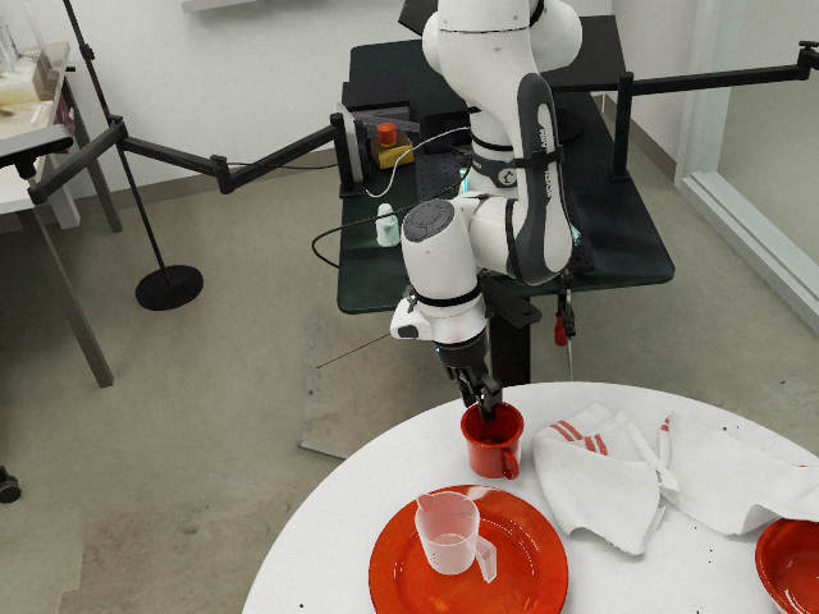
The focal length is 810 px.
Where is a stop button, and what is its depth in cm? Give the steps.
Location: (387, 157)
Edges: (371, 150), (410, 140)
Apparent span = √((410 - 371)² + (150 - 140)²) = 40 px
True span ≈ 8.9 cm
Depth = focal length · true span / apparent span = 810 · 8.9 / 40 = 180.2 cm
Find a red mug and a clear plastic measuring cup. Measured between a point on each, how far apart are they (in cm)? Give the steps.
Red mug: pixel (492, 459), depth ≈ 116.6 cm
Clear plastic measuring cup: pixel (458, 527), depth ≈ 110.2 cm
Gap across the image ≈ 9.5 cm
Depth gap = 116.6 - 110.2 = 6.4 cm
Total distance = √(gap across the image² + depth gap²) = √(9.5² + 6.4²) = 11.5 cm
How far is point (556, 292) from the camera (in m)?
1.425
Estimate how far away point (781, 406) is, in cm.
220.4
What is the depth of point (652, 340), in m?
2.444
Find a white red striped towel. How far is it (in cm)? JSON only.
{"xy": [739, 481], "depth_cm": 113.2}
